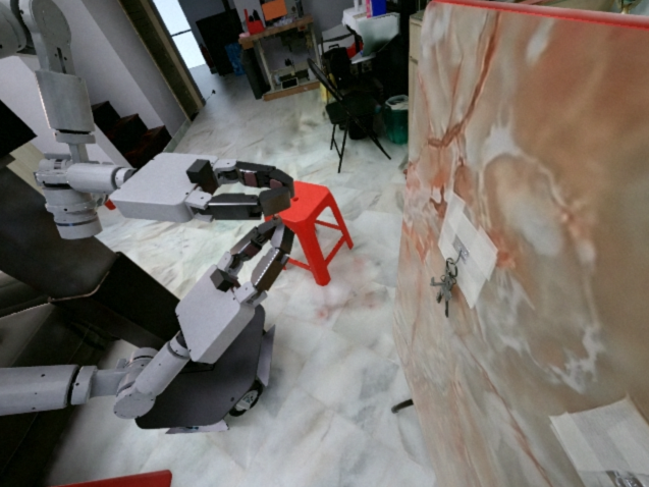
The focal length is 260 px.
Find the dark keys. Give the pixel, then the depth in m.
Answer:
(446, 283), 0.324 m

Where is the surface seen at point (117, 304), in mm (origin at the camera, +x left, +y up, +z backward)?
(532, -156, -665)

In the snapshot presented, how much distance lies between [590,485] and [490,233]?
0.205 meters

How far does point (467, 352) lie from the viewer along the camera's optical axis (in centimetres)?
35.9

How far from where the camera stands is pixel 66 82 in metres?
0.637

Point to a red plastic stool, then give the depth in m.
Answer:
(306,212), 1.196 m

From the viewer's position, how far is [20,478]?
39.65 inches

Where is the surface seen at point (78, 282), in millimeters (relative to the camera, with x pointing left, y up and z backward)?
(566, -90, -596)

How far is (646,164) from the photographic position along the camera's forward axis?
0.124 m

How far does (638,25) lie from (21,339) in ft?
5.860

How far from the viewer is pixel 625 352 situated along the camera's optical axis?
0.491 ft

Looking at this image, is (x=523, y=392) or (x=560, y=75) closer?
(x=560, y=75)

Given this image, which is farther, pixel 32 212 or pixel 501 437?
pixel 32 212

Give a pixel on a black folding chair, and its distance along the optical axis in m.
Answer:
(366, 100), 2.017 m

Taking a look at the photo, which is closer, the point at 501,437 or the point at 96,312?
the point at 501,437

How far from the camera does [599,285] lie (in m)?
0.157

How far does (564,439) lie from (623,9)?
1536 mm

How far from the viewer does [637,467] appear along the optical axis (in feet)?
0.509

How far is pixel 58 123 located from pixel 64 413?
4.299 feet

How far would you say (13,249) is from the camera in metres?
0.502
